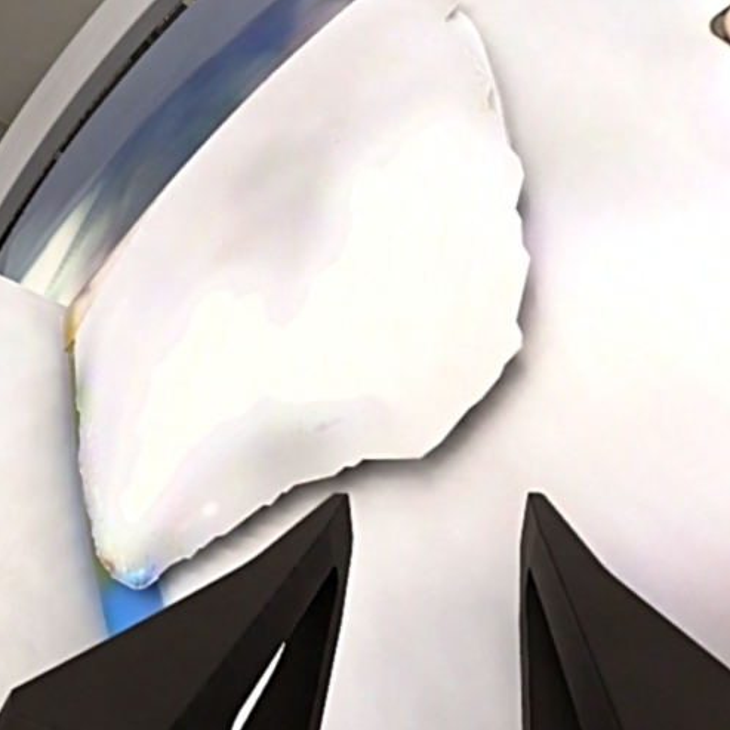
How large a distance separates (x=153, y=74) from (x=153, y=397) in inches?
22.61

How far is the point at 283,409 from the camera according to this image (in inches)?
9.98

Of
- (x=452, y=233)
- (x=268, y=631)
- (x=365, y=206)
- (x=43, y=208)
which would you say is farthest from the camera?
(x=43, y=208)

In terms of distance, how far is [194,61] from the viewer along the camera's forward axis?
1.997 feet

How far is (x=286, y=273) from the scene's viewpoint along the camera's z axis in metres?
0.283

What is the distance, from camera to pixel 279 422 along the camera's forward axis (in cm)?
25.3

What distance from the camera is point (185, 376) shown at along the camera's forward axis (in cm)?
30.8

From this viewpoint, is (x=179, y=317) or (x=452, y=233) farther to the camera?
(x=179, y=317)

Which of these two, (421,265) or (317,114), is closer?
(421,265)

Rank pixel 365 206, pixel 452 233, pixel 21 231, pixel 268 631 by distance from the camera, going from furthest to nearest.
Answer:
1. pixel 21 231
2. pixel 365 206
3. pixel 452 233
4. pixel 268 631

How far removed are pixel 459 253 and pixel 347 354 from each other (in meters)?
0.062

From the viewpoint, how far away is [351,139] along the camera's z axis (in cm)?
29.0

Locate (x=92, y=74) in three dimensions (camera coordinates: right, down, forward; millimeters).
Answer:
(-471, -493, 832)

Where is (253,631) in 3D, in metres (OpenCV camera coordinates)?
(-0.014, 0.031, 0.063)

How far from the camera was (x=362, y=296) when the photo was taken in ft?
0.810

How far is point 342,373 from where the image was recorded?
23.9cm

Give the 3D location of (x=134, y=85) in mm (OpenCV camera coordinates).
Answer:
(-339, -403, 728)

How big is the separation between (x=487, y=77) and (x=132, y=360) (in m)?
0.265

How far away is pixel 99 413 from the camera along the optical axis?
35.9cm

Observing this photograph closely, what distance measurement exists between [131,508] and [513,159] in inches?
10.55

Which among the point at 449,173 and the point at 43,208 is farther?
the point at 43,208

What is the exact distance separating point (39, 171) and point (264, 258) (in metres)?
0.877
